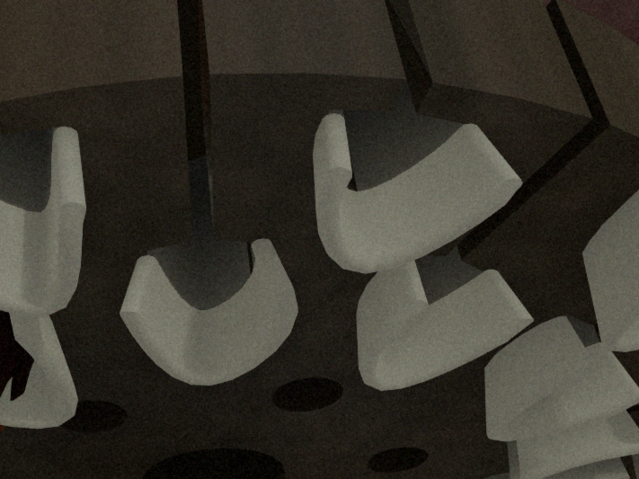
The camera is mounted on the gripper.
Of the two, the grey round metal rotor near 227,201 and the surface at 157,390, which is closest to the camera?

The grey round metal rotor near 227,201

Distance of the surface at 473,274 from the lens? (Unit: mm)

About 85 mm

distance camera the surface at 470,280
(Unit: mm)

About 85 mm

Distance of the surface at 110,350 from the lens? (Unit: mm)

About 86 mm

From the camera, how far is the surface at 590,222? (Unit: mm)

About 80 mm

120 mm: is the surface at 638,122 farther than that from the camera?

No

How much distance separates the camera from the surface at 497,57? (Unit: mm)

About 69 mm

